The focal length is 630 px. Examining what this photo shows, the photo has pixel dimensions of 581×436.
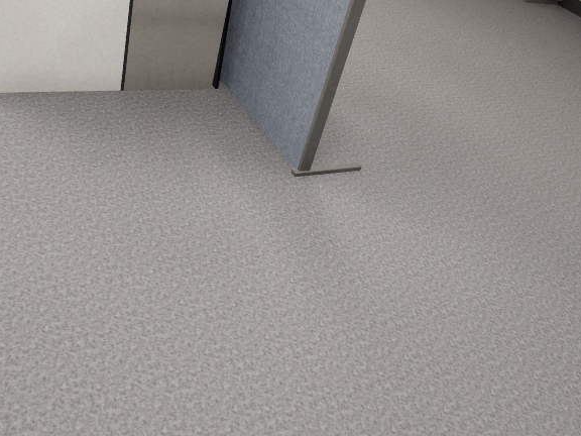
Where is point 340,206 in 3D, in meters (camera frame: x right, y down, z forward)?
(0.161, -0.038, 2.051)

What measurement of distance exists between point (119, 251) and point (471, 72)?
7.846ft

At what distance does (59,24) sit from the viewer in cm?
201.9

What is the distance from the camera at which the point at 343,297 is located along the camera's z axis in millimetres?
1709

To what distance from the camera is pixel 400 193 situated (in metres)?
2.21

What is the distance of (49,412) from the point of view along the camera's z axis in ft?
4.01

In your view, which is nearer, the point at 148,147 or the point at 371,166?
the point at 148,147

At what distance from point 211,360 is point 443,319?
0.68m

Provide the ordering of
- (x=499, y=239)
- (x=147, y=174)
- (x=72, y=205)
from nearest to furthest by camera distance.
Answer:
1. (x=72, y=205)
2. (x=147, y=174)
3. (x=499, y=239)

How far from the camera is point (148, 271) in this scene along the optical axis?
1594 mm

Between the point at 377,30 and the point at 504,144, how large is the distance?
1.14 m

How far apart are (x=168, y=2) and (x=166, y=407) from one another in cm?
142.5

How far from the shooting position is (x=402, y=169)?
7.712ft

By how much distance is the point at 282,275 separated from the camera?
5.632 feet

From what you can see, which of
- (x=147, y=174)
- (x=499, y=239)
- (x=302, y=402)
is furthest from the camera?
(x=499, y=239)

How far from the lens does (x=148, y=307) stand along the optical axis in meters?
1.50

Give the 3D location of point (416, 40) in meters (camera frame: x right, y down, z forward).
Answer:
(0.699, -0.987, 3.541)

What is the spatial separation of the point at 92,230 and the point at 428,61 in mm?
2255

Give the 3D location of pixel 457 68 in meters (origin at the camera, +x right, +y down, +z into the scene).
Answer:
(0.880, -0.791, 3.359)

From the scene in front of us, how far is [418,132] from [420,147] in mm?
128

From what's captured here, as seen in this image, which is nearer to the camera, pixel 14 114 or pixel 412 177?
pixel 14 114

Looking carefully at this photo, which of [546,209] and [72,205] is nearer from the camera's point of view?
[72,205]

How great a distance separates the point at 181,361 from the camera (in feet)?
4.60
